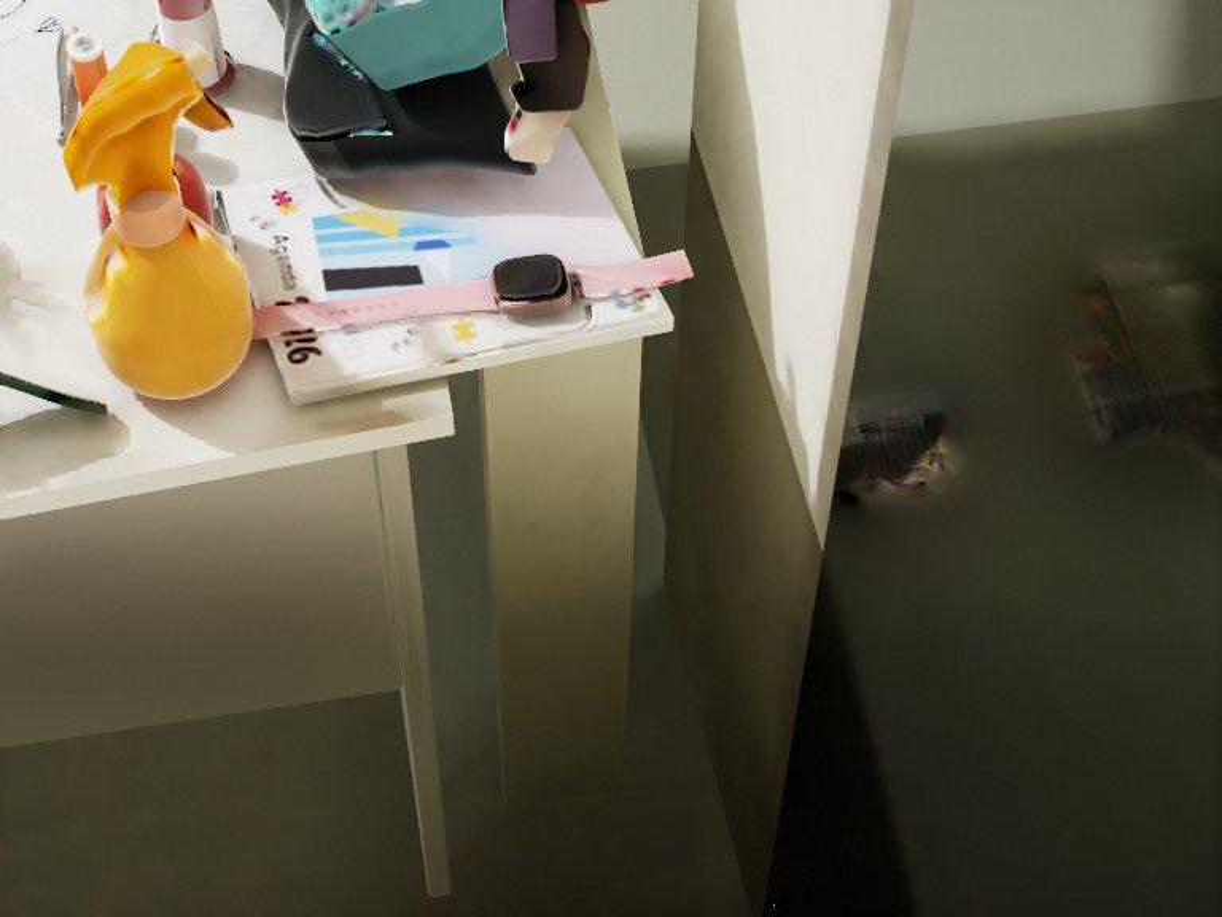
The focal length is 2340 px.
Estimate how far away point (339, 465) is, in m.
1.294
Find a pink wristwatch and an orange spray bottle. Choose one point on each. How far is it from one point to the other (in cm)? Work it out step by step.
Pink wristwatch: pixel (544, 292), depth ~ 124.9 cm
Orange spray bottle: pixel (202, 311), depth ~ 118.0 cm
Offset across the image ~ 17.1 cm
Depth offset = 124.9 - 118.0 = 6.9 cm
Distance = sqrt(offset across the image**2 + depth offset**2) = sqrt(17.1**2 + 6.9**2) = 18.4 cm
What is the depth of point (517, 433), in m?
1.406
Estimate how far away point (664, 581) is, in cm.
193.6
